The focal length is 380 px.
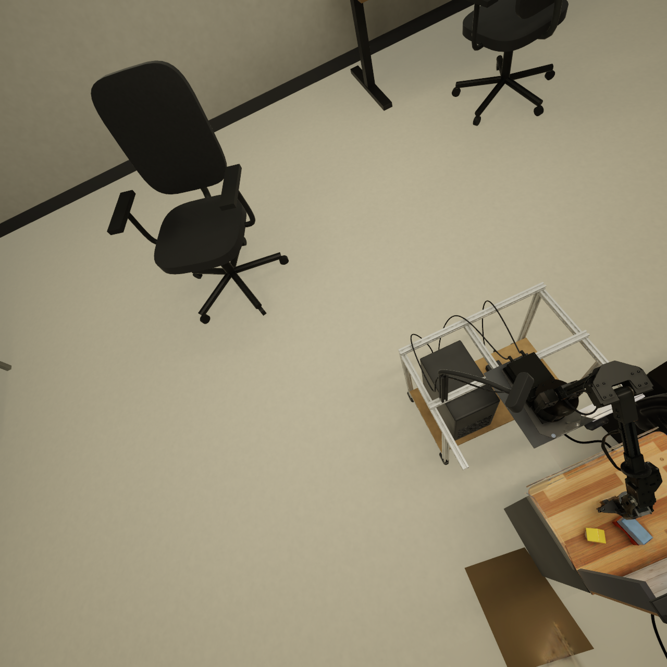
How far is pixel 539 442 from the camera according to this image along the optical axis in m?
1.071

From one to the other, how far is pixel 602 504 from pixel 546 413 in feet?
0.781

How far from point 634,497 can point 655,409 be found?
19.21 inches

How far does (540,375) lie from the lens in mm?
1099

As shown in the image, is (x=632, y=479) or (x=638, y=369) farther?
(x=632, y=479)

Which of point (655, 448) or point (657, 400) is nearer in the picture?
point (655, 448)

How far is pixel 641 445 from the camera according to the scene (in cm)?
103.0

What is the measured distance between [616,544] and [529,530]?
321 millimetres

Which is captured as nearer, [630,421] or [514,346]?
[630,421]

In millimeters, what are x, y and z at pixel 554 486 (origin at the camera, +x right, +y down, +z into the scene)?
(594, 413, 1035)

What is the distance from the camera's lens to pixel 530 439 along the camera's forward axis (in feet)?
3.543

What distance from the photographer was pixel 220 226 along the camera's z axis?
1953 mm

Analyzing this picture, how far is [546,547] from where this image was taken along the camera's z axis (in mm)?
1131

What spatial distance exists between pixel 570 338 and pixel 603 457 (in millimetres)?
356

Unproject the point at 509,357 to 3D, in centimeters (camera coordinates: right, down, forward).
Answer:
(52.9, 7.3, 115.7)

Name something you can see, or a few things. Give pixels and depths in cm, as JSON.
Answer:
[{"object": "blue rectangular block", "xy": [635, 531], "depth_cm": 90.4}]

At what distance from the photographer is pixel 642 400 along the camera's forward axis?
1.181 m

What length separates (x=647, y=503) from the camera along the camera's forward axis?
796 mm
